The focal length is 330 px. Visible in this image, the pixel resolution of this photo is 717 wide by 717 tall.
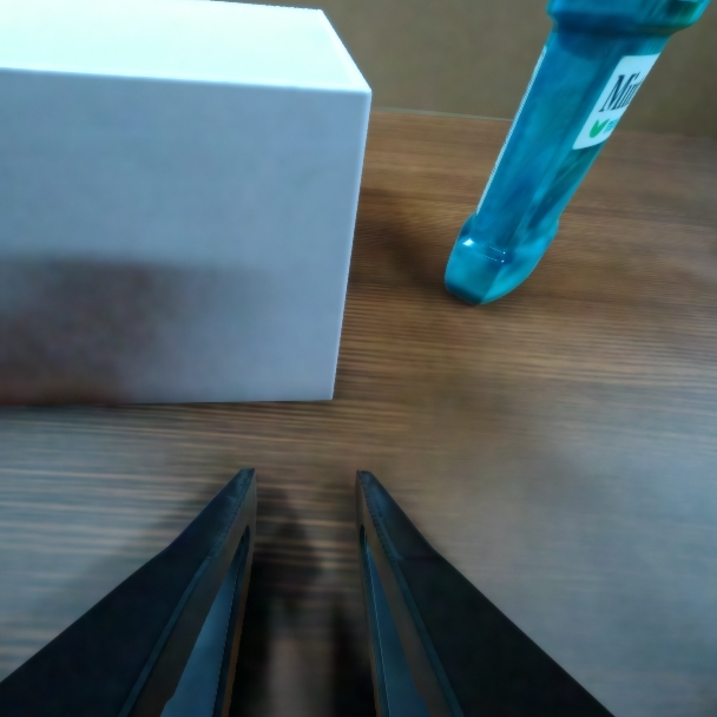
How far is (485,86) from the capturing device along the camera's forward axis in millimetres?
361

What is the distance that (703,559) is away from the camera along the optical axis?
0.355ft

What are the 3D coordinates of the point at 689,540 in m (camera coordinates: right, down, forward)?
(0.093, 0.050, 0.111)

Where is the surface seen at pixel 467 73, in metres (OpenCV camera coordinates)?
(0.117, -0.321, 0.350)

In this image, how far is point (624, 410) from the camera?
0.450 feet

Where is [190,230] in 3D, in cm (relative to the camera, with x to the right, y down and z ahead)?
(-3.5, -2.7, 6.1)

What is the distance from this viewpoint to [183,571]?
0.162 ft

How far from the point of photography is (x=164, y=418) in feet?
0.35

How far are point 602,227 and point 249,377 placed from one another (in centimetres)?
25.8

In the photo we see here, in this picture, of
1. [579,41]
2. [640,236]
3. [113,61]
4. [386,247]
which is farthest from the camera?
[640,236]

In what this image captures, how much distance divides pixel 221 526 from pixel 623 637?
10.0 cm

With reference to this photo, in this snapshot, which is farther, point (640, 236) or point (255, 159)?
point (640, 236)

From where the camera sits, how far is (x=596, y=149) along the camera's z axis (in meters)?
0.12

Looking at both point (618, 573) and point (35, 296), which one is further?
point (618, 573)

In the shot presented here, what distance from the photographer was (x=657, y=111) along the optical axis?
402mm

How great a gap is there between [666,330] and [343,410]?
0.533 feet

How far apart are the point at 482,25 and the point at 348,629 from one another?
0.49m

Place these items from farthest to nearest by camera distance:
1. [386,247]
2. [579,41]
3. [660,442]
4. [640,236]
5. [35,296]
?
[640,236] > [386,247] > [660,442] > [579,41] > [35,296]

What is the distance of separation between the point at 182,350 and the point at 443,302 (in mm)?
120

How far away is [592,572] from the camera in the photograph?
101 millimetres

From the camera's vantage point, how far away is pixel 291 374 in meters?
0.10

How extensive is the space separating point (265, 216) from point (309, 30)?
0.09 metres

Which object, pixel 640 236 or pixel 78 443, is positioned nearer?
pixel 78 443
